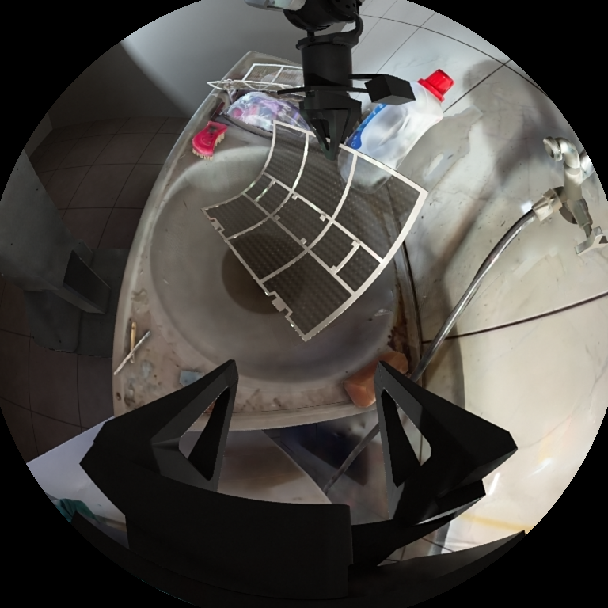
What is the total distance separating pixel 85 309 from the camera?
59.3 cm

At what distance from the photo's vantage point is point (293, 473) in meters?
0.359

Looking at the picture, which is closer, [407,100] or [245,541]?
[245,541]

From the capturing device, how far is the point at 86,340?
1.993 ft

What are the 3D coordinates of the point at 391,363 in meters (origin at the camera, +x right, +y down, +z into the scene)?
(0.129, 0.088, 0.301)

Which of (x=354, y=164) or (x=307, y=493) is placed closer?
(x=354, y=164)

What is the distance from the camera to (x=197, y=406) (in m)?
0.068

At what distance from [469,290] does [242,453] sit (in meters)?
0.580

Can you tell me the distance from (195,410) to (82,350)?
3.462ft

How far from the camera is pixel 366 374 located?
11.53 inches

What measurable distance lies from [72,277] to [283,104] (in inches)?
29.81

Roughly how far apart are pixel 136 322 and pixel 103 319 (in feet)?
2.628

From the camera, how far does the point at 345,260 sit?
0.929 ft

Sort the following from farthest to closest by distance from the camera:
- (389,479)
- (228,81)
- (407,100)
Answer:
(228,81)
(407,100)
(389,479)

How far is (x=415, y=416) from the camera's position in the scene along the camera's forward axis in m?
0.063

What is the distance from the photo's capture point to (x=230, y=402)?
0.100 metres

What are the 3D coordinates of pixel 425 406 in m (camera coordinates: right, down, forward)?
(0.039, 0.033, 0.059)
